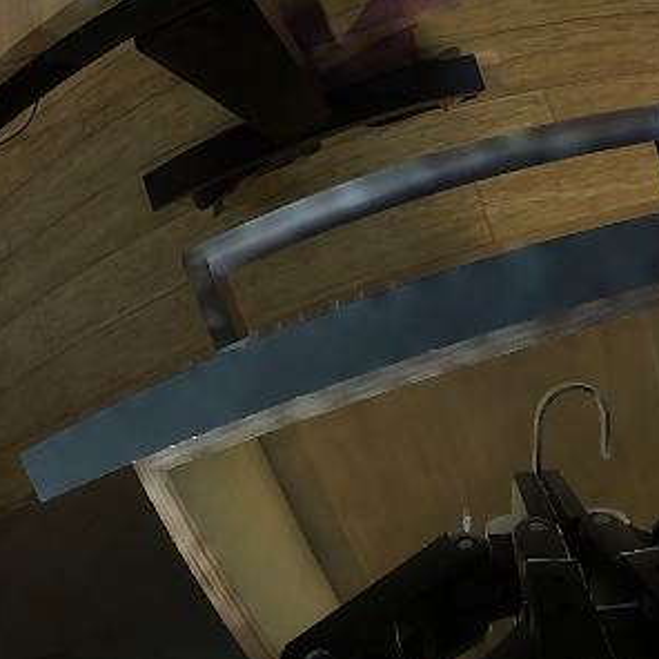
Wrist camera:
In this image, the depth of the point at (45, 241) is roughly 1.11 metres.
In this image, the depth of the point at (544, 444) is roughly 0.24 metres.
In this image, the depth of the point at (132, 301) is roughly 1.09 metres.
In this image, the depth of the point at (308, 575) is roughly 0.25 metres.
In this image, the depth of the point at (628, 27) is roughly 0.83 metres.
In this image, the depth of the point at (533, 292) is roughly 0.12 metres.
